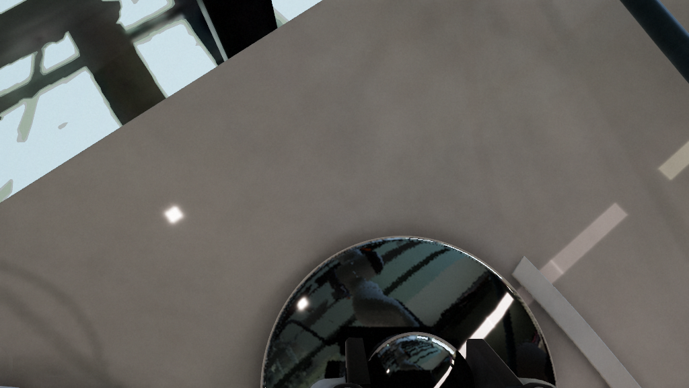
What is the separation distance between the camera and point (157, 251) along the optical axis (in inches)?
8.20

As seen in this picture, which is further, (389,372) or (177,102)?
(177,102)

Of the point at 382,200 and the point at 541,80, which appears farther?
the point at 541,80

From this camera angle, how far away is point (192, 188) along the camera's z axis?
0.218m

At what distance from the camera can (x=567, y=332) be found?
0.197 meters

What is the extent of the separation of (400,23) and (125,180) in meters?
0.186

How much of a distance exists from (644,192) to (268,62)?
0.226 metres

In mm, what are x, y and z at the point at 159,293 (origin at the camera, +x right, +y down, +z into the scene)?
(-93, 50, 202)

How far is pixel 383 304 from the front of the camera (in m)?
0.175

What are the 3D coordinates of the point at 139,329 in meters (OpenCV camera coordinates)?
(-0.101, 0.067, 0.197)

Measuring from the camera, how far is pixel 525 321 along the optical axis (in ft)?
0.580

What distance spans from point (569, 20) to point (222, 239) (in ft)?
0.815

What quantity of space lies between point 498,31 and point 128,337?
270 millimetres

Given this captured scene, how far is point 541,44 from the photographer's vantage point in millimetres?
247

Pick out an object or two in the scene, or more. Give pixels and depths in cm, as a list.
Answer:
- white strip [570, 316]: 19.9 cm

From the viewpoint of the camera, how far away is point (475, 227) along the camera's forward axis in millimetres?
214

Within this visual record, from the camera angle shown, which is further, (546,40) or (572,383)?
(546,40)

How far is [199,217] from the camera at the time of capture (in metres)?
0.214
